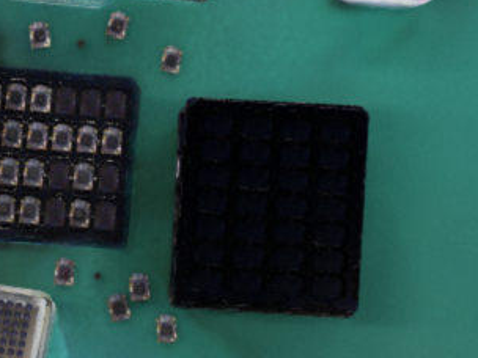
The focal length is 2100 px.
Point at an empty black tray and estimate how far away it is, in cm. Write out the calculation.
Pixel: (260, 208)
Endpoints: (264, 308), (276, 103)
Size in the image = √((276 − 264)² + (308 − 103)²) = 205 px
Real size ≈ 40.2 cm
Distance from the camera = focal length × real size / size in the image = 2100 × 40.2 / 205 = 411.8 cm
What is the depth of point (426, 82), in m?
4.51
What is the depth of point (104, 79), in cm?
438.9
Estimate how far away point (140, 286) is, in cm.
430.1
